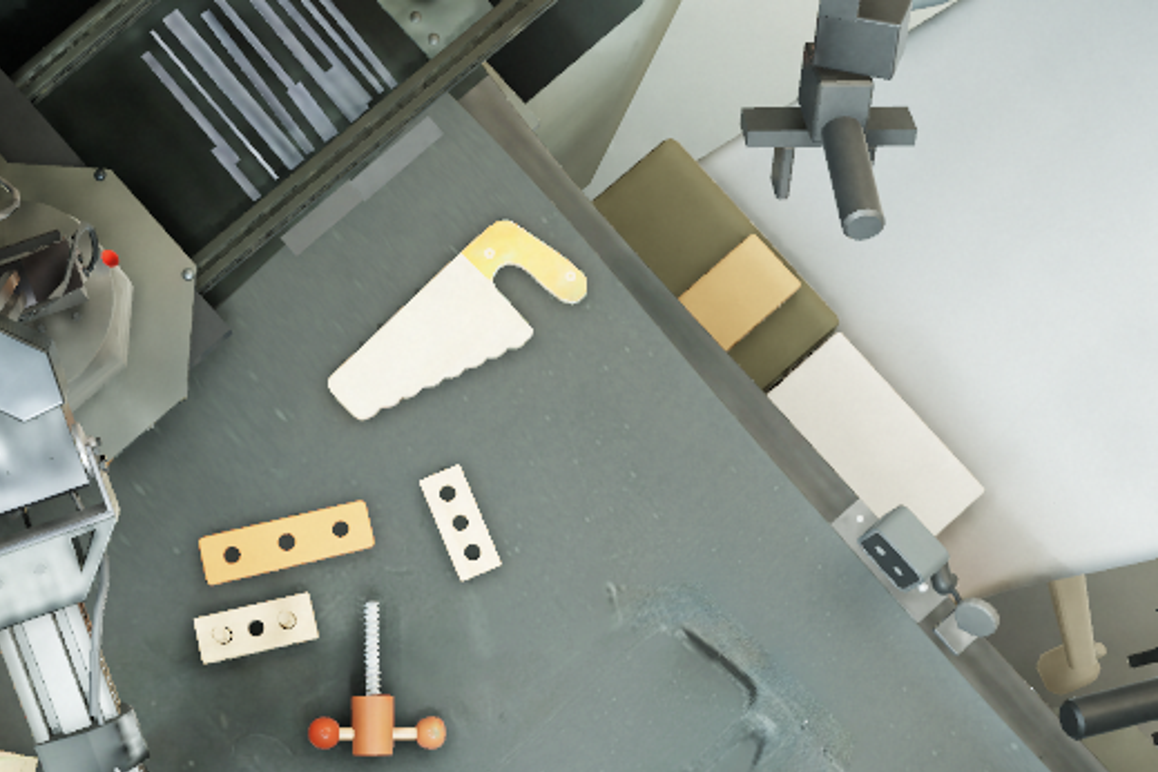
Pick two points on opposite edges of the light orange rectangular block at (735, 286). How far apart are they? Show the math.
Real span ≈ 5.4 cm
Edge pixels: (716, 264), (763, 318)
Apparent span = √((763 − 716)² + (318 − 264)²) = 72 px
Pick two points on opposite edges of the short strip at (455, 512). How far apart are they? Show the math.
Real span ≈ 7.0 cm
Edge pixels: (439, 473), (481, 573)
Apparent span = √((481 − 439)² + (573 − 473)²) = 108 px
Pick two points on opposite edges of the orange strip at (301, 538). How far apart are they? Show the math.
Real span ≈ 11.0 cm
Edge pixels: (203, 562), (370, 522)
Apparent span = √((370 − 203)² + (562 − 522)²) = 172 px
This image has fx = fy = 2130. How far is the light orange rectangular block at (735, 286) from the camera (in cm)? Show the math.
Distance from the camera = focal length × real span ÷ apparent span = 2130 × 5.4 ÷ 72 = 159.8 cm
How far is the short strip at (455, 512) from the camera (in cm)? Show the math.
Distance from the camera = focal length × real span ÷ apparent span = 2130 × 7.0 ÷ 108 = 138.1 cm
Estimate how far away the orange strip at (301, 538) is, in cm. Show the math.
Distance from the camera = focal length × real span ÷ apparent span = 2130 × 11.0 ÷ 172 = 136.2 cm
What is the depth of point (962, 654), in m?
1.36
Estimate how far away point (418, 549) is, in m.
1.37
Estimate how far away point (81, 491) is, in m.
1.38
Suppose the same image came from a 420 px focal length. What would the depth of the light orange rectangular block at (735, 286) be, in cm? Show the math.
Distance from the camera = focal length × real span ÷ apparent span = 420 × 5.4 ÷ 72 = 31.5 cm
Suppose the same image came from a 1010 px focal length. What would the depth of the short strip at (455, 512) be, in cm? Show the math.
Distance from the camera = focal length × real span ÷ apparent span = 1010 × 7.0 ÷ 108 = 65.5 cm
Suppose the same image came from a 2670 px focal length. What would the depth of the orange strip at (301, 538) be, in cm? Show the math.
Distance from the camera = focal length × real span ÷ apparent span = 2670 × 11.0 ÷ 172 = 170.8 cm
